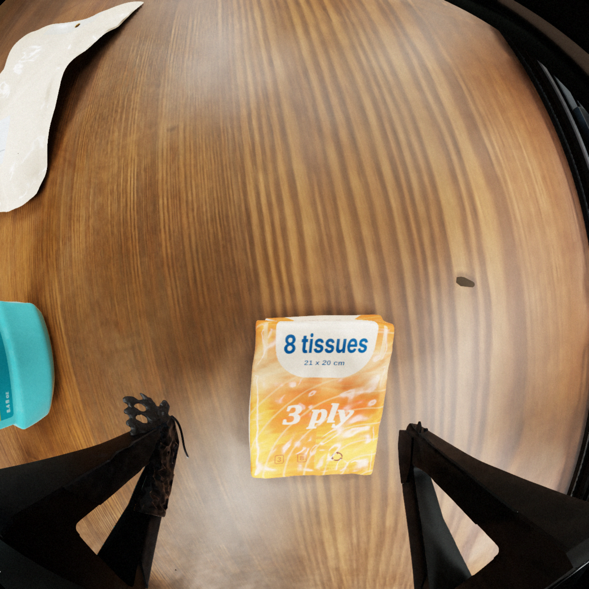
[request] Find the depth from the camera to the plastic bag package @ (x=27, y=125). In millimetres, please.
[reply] Approximately 104 mm.
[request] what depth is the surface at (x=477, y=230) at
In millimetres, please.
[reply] Approximately 126 mm.
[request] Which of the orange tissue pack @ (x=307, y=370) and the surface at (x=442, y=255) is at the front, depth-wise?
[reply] The orange tissue pack @ (x=307, y=370).
